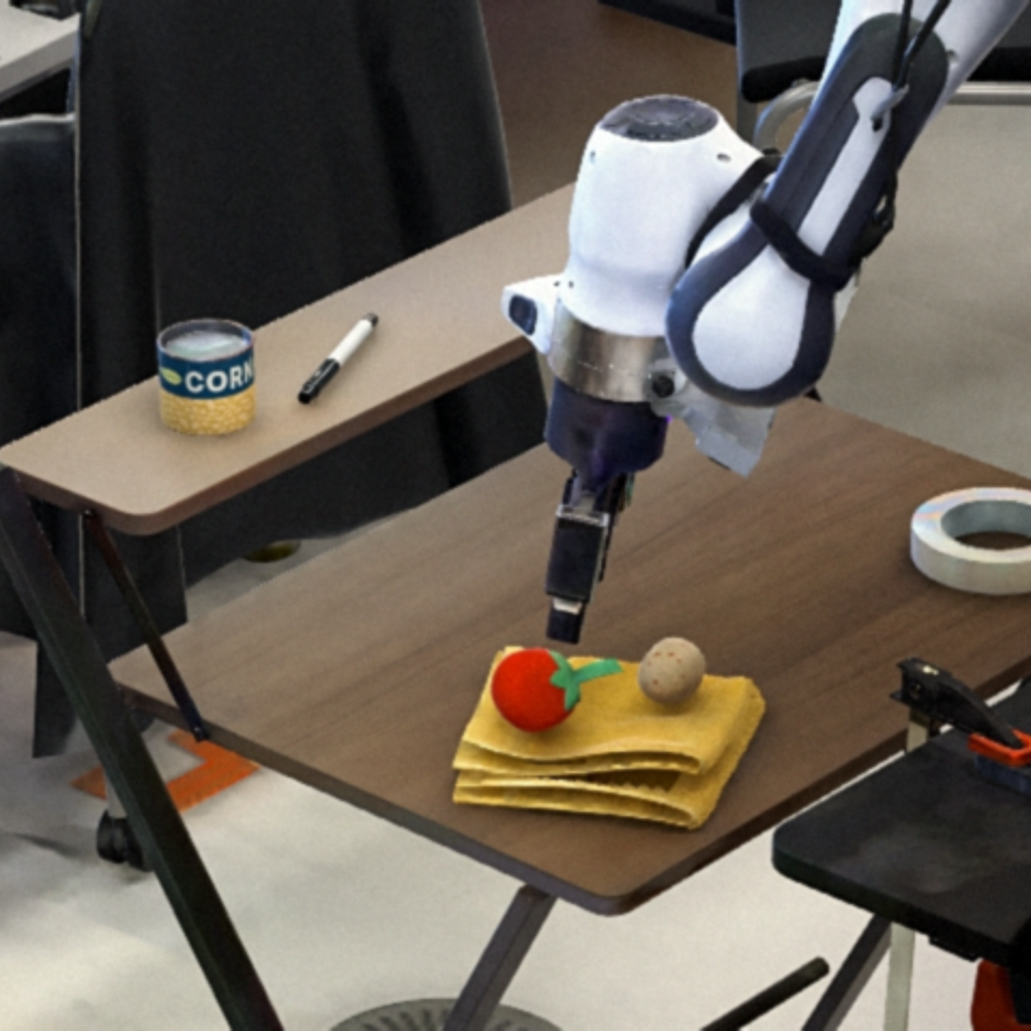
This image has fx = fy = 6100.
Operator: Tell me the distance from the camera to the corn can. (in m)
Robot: Roughly 4.01 meters.
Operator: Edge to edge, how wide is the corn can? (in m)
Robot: Roughly 0.06 meters.
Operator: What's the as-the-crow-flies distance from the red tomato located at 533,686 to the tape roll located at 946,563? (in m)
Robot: Roughly 0.37 meters.
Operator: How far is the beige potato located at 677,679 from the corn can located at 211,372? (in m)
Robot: Roughly 0.38 meters.
